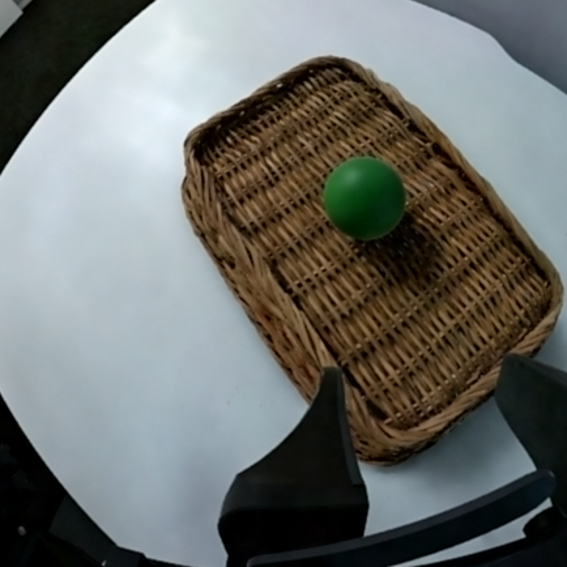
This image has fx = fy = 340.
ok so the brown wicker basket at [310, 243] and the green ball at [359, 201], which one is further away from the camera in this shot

the brown wicker basket

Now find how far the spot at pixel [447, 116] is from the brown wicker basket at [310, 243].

19.7 centimetres

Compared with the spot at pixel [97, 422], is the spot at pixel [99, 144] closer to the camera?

nope

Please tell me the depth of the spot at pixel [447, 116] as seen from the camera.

26.1 centimetres

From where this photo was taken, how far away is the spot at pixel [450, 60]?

27.3 centimetres

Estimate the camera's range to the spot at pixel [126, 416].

26.5 centimetres

